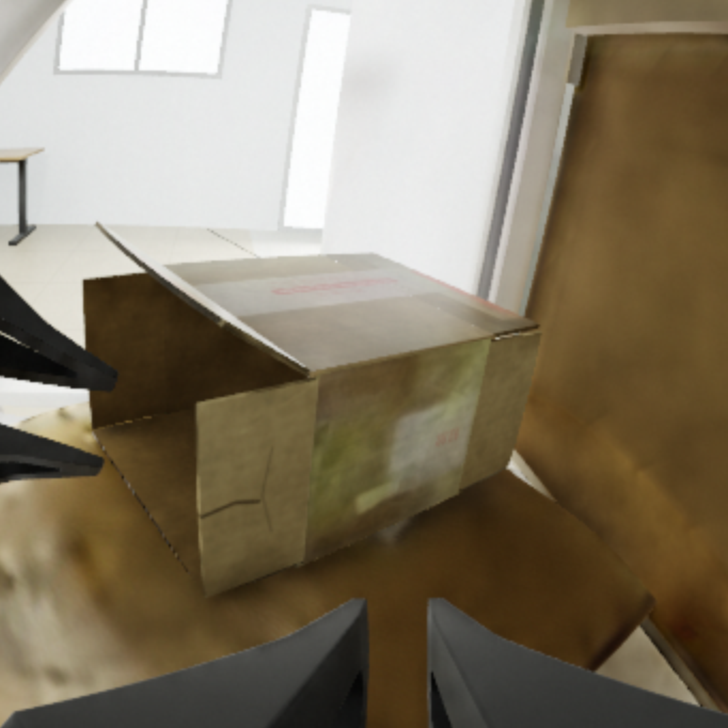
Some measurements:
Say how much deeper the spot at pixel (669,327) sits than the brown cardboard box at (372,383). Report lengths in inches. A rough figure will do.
5 inches
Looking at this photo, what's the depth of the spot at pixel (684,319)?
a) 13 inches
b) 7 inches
a
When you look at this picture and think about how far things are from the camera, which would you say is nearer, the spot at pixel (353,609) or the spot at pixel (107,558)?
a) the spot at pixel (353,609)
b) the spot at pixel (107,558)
a
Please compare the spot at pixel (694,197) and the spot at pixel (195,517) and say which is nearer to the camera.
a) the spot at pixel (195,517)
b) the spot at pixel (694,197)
a
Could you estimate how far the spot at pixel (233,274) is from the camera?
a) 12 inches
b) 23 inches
a
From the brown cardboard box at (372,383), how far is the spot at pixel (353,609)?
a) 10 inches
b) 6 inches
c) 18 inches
b
